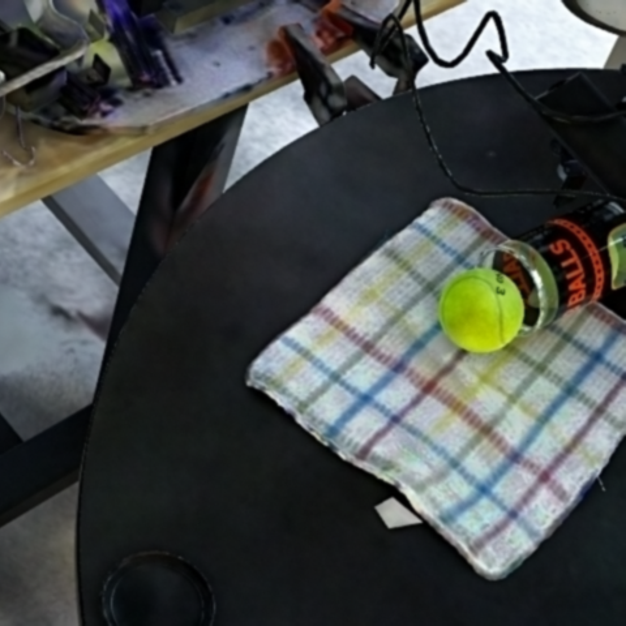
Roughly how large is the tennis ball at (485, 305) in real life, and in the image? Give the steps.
True size ≈ 6.6 cm
Edges: (451, 340), (511, 280)
Apparent size = √((511 − 451)² + (340 − 280)²) = 85 px
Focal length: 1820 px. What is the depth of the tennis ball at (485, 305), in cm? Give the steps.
Distance = focal length × true size ÷ apparent size = 1820 × 6.6 ÷ 85 = 141.3 cm
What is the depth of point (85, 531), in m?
1.303
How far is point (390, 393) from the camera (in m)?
1.419
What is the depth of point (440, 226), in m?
1.532
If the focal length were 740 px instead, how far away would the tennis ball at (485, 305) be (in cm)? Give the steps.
Distance = focal length × true size ÷ apparent size = 740 × 6.6 ÷ 85 = 57.5 cm
